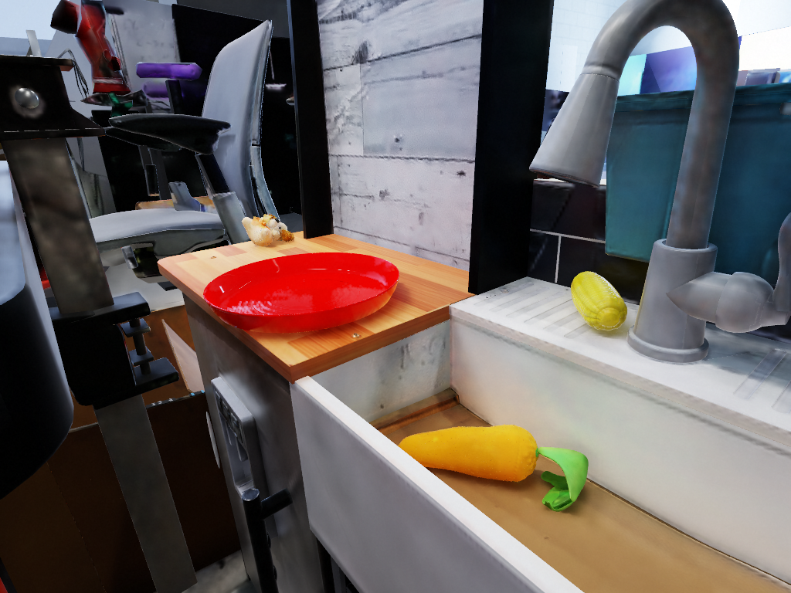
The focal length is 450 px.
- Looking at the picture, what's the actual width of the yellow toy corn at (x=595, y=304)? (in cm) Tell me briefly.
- 3.4 centimetres or so.
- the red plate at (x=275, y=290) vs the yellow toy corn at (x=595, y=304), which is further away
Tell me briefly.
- The red plate, I'd say.
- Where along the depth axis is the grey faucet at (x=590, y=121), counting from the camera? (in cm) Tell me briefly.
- The grey faucet at (x=590, y=121) sits about 22.5 centimetres away.
